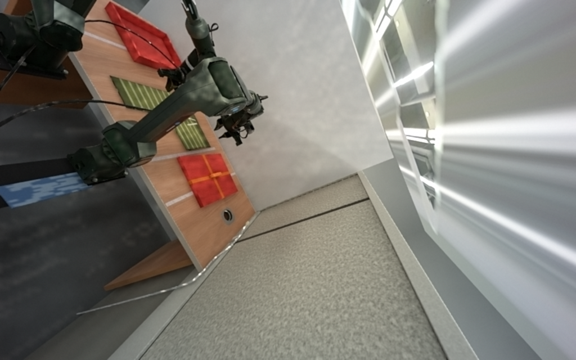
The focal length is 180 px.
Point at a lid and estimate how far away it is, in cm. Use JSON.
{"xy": [214, 170], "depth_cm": 84.1}
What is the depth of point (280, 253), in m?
0.522
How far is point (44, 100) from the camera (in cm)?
93.7
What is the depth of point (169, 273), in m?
0.798
